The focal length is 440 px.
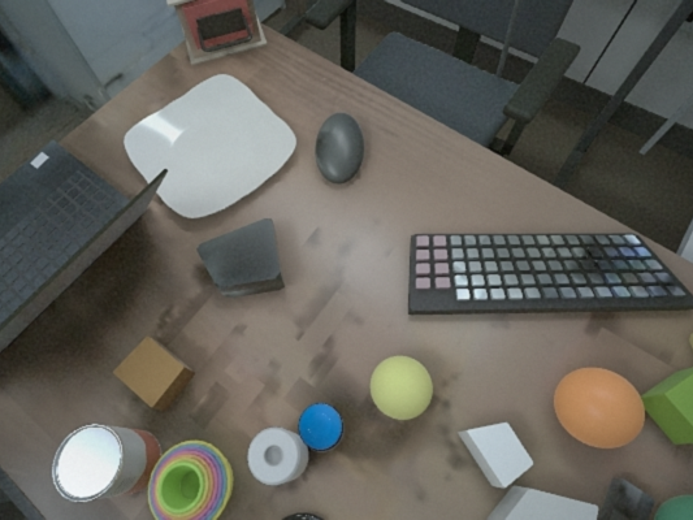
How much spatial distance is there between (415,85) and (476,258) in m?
0.765

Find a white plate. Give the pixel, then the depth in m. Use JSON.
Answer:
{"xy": [222, 144], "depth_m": 0.647}

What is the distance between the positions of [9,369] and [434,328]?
52.4cm

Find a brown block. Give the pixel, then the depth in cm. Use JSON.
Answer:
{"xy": [150, 363], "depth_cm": 47.8}

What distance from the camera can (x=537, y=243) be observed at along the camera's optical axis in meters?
0.560

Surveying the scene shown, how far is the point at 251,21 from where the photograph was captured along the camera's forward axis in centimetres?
70.0

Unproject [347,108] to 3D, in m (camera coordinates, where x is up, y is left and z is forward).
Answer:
(0.235, -0.001, 0.680)

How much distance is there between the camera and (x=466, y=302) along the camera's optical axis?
530 mm

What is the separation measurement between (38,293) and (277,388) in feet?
0.867

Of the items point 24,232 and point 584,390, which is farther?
point 24,232

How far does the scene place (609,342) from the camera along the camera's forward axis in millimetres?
529

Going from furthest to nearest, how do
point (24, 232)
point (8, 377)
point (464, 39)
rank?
point (464, 39) > point (24, 232) > point (8, 377)

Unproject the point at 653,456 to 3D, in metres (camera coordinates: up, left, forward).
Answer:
(-0.207, -0.321, 0.480)

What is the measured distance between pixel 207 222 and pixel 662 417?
0.579m

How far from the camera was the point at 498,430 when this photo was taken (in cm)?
45.1

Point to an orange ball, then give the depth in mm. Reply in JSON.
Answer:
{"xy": [606, 424], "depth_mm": 425}

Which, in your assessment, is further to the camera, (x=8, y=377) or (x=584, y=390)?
(x=8, y=377)

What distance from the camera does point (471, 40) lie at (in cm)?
120.6

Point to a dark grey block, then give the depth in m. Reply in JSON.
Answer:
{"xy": [254, 246], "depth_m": 0.538}

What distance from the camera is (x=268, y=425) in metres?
0.490

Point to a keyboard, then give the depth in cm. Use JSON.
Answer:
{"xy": [555, 260], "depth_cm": 55.2}

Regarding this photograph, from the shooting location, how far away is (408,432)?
48.8cm
